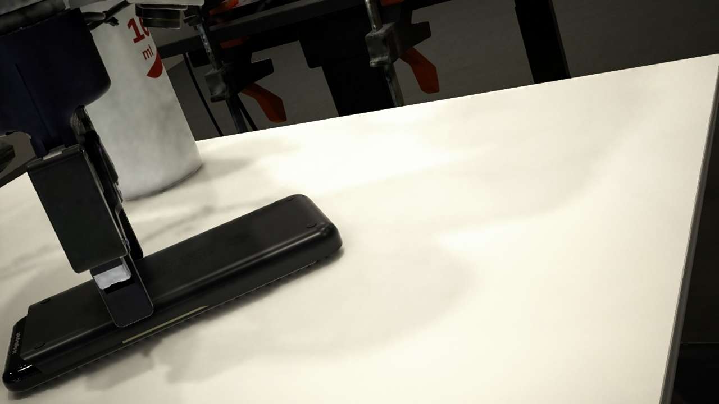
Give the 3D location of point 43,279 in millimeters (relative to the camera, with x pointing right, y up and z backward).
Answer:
(-236, -58, -599)

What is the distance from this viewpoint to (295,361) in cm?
38.5

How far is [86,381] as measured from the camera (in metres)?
0.433

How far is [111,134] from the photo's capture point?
2.255 feet

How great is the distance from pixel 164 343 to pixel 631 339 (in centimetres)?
25.1

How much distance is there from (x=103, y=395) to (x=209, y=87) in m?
0.557

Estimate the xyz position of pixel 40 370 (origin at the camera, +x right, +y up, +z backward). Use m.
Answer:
(-0.173, -0.091, -0.435)

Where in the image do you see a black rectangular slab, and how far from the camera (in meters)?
(179,282), 0.460 meters

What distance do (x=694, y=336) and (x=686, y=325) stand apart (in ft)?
0.125

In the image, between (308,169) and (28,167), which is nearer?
(28,167)

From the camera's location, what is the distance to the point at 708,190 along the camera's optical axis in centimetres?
188.7

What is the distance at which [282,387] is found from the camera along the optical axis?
1.208ft

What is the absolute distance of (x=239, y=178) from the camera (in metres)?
0.673

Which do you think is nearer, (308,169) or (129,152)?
(308,169)

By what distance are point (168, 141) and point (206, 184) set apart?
0.058 m

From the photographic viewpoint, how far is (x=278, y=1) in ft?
3.009

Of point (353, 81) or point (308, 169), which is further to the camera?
point (353, 81)

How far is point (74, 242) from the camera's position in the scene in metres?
0.390
